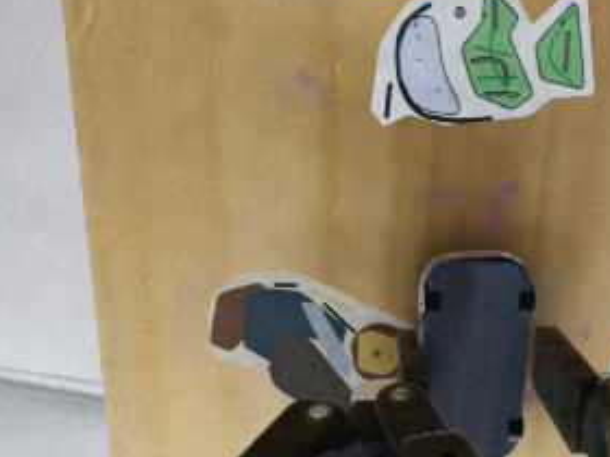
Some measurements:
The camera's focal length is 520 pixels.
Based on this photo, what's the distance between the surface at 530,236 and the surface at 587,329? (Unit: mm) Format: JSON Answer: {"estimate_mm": 39}
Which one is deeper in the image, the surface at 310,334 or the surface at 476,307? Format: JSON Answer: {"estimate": "surface at 310,334"}
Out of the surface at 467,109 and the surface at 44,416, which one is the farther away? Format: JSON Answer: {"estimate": "surface at 44,416"}
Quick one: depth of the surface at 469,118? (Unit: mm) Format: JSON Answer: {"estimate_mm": 150}
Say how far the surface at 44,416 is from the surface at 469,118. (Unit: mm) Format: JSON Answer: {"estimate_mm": 842}
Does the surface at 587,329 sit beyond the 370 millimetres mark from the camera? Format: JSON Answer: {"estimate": false}
